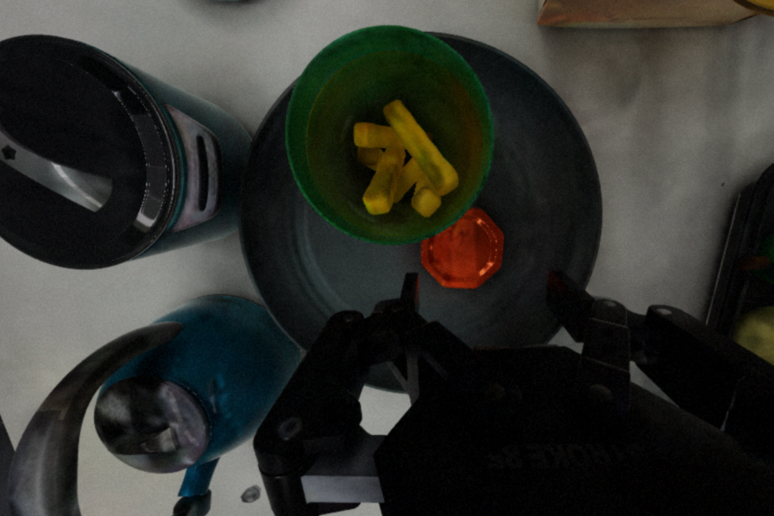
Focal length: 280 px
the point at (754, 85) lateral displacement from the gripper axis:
Right: 21.5 cm
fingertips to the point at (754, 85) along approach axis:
8.7 cm
